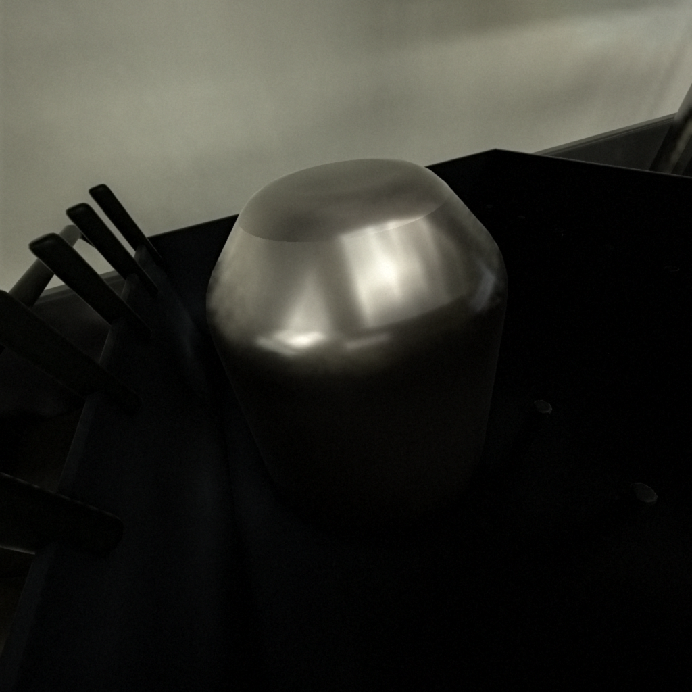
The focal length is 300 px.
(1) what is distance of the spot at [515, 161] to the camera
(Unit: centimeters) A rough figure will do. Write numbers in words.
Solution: Twenty-three centimetres
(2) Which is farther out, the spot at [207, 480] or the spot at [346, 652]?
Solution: The spot at [207, 480]
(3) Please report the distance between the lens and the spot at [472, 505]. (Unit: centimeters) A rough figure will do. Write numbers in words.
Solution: Fifteen centimetres
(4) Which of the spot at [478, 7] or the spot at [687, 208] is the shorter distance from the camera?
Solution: The spot at [687, 208]
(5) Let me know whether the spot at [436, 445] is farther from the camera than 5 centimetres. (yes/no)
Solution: Yes
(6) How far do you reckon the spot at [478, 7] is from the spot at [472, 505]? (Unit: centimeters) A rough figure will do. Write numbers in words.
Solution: Thirty-five centimetres
